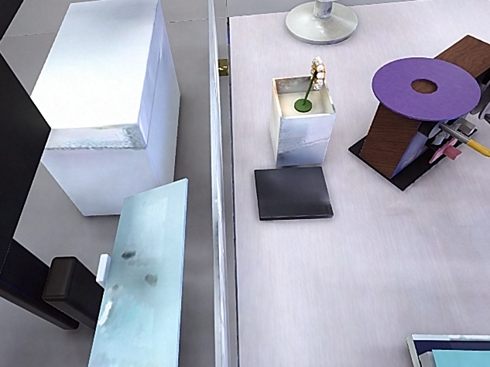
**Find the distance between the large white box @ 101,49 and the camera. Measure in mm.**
512mm

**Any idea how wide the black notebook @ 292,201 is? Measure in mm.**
112mm

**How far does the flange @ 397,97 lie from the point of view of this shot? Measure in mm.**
483mm

